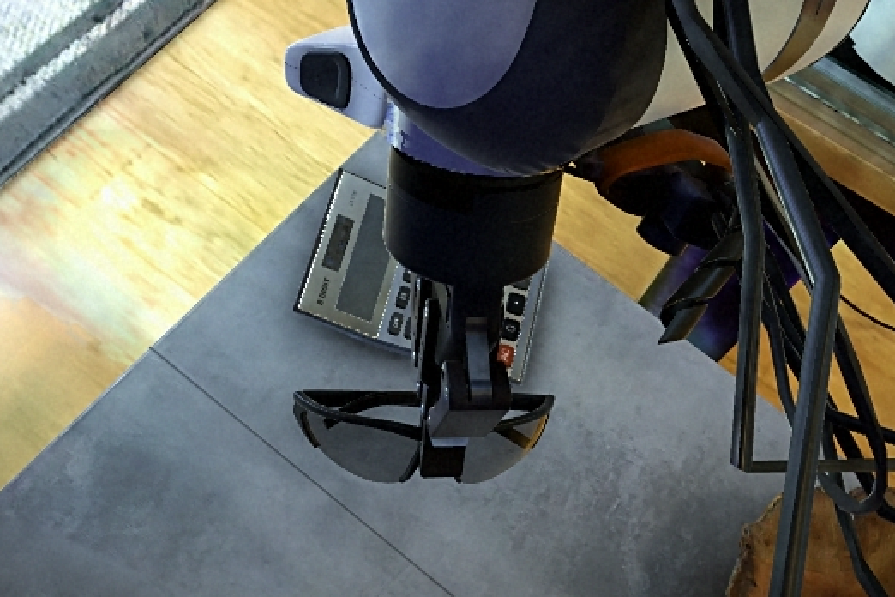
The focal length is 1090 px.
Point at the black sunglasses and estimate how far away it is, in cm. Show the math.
Location: (347, 431)
Endpoints: (356, 474), (358, 391)
Apparent size = √((358 - 356)² + (474 - 391)²) = 83 px
Real size ≈ 4.4 cm
Distance = focal length × real size / apparent size = 1090 × 4.4 / 83 = 57.8 cm
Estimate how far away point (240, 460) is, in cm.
61.1
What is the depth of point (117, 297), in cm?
144.2
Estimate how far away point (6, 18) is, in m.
1.592
